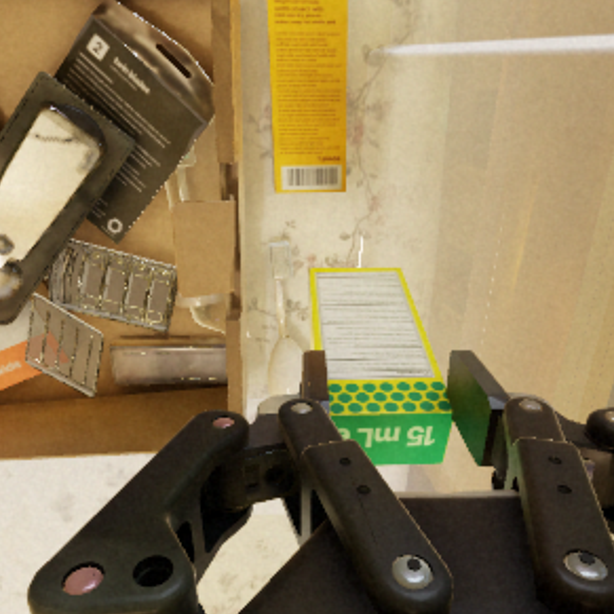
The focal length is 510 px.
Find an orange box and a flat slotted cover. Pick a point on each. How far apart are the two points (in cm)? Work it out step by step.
Orange box: at (304, 28), depth ≈ 30.0 cm
Flat slotted cover: at (74, 363), depth ≈ 36.2 cm
Gap across the image ≈ 25.9 cm
Depth gap = 36.2 - 30.0 = 6.2 cm
Distance = √(gap across the image² + depth gap²) = √(25.9² + 6.2²) = 26.6 cm
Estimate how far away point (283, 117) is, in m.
0.317
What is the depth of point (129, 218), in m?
0.339
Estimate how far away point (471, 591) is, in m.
0.077
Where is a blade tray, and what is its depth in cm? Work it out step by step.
Location: (112, 292)
Opposite edges: (104, 318), (121, 251)
Apparent span = √((121 - 104)² + (318 - 251)²) = 69 px
Actual span ≈ 4.9 cm
Distance = focal length × actual span / apparent span = 510 × 4.9 / 69 = 36.2 cm
